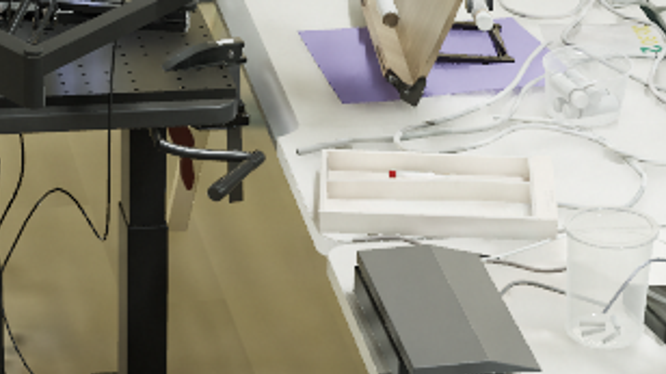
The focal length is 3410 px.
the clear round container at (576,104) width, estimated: 0.11m
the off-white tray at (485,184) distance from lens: 4.23m
